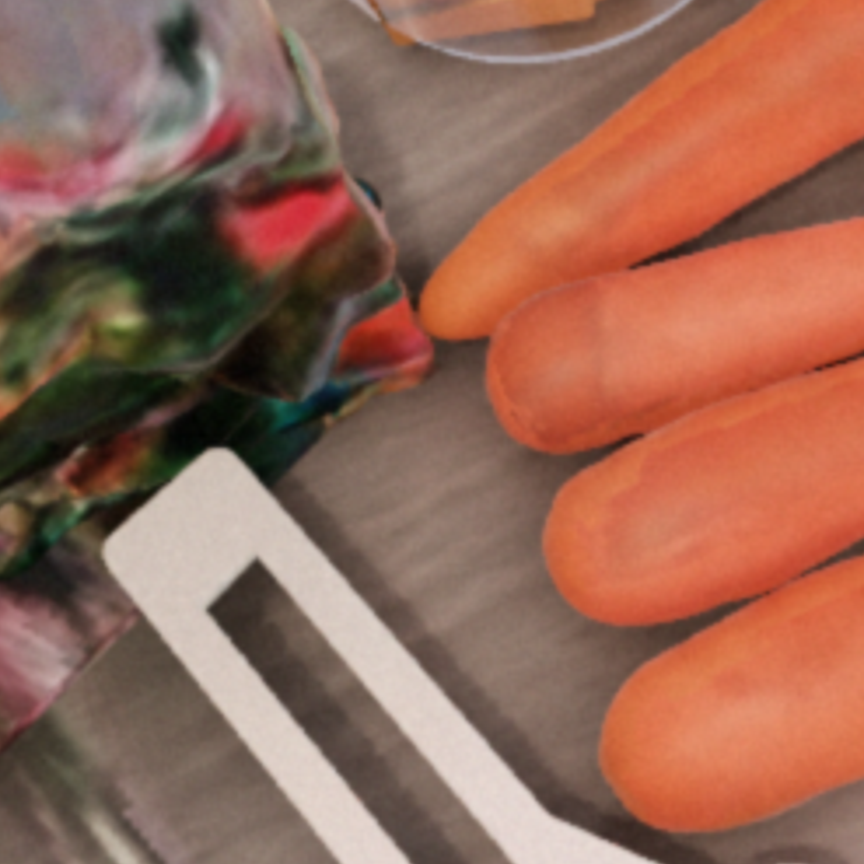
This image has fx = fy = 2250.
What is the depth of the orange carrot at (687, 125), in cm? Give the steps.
Actual span ≈ 3.4 cm
Opposite edges: (655, 80), (744, 203)
Apparent span = sqrt((744 - 655)^2 + (203 - 80)^2) = 152 px
Distance = focal length * actual span / apparent span = 2250 * 3.4 / 152 = 50.3 cm
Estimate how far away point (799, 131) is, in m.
0.505
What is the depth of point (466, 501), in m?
0.518
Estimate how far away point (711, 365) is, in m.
0.491
